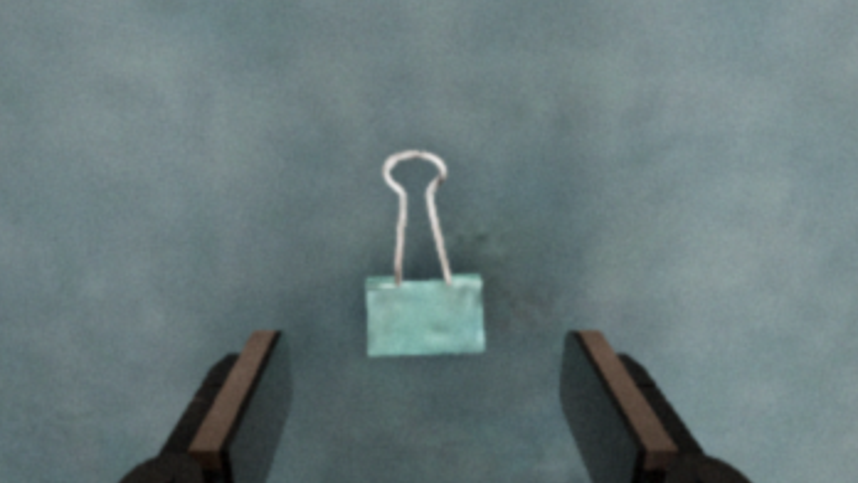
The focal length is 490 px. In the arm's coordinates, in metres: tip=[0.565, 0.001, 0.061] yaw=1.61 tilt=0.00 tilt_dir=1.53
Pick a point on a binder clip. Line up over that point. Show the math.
Binder clip: pixel (417, 311)
Going straight down, the gripper lands at: (424, 325)
Offset right in the image ≈ -0.002 m
Offset up in the image ≈ 0.003 m
Image right, in the arm's axes = (cos(yaw), sin(yaw)) = (cos(1.61), sin(1.61)) = (-0.039, 0.999)
Image up, in the arm's axes = (-sin(yaw), cos(yaw)) = (-0.999, -0.039)
Move = offset right × image right + offset up × image up = -0.002 × (-0.039, 0.999) + 0.003 × (-0.999, -0.039) = (-0.003, -0.002) m
New position = tip + move = (0.565, 0.001) + (-0.003, -0.002) = (0.562, -0.001) m
Length of the move = √((-0.003)² + (-0.002)²) = 0.004 m
Lined up before moving (within 0.02 m)? 0.004 < 0.02, so yes
